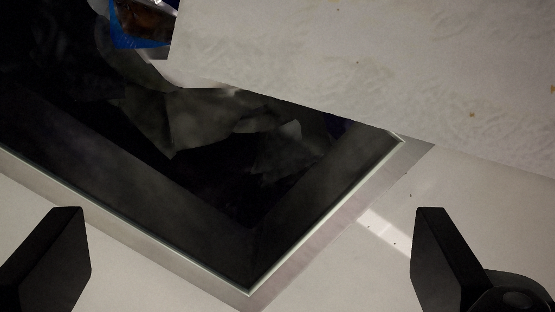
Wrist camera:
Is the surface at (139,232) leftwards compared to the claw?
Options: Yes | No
Yes

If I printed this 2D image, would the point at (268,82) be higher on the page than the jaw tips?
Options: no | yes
yes

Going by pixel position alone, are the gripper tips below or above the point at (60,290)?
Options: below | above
above

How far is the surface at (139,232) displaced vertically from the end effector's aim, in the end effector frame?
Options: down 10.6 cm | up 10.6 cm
down 10.6 cm

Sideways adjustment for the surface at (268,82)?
Right 0.2 cm.

